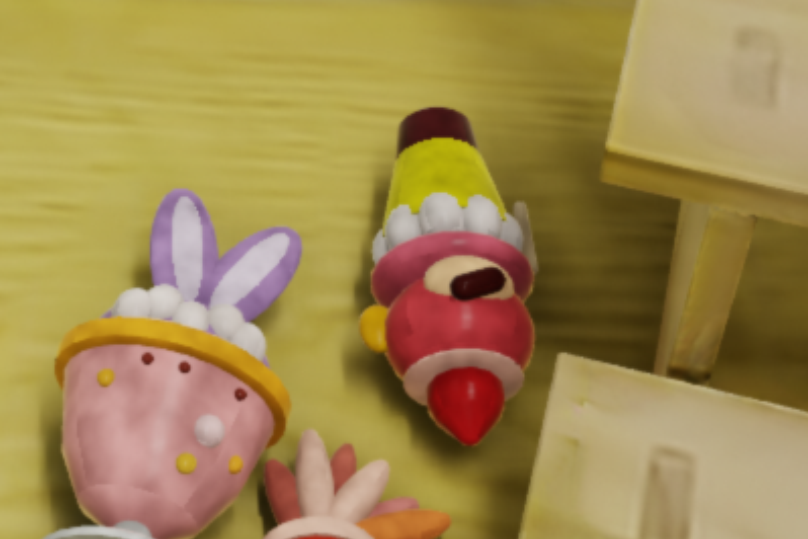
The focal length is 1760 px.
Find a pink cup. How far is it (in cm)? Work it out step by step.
Position in the image: (132, 463)
Opposite edges: (54, 374), (261, 453)
Apparent size = sqrt((261 - 54)^2 + (453 - 374)^2) = 222 px
Physical size: about 5.0 cm
Distance from the camera = focal length * physical size / apparent size = 1760 * 5.0 / 222 = 39.6 cm
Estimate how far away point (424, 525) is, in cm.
38.4
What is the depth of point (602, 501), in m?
0.346
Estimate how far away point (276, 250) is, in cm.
42.9
